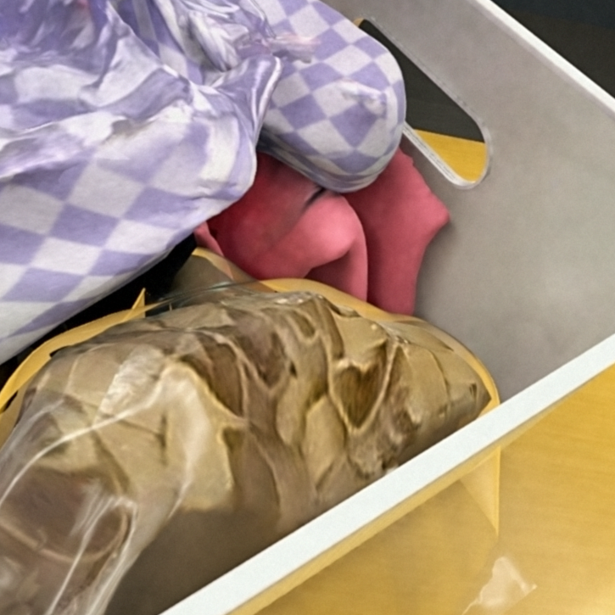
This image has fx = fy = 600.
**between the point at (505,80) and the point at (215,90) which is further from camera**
the point at (505,80)

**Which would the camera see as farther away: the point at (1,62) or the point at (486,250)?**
the point at (486,250)

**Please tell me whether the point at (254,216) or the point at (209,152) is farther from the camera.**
the point at (254,216)

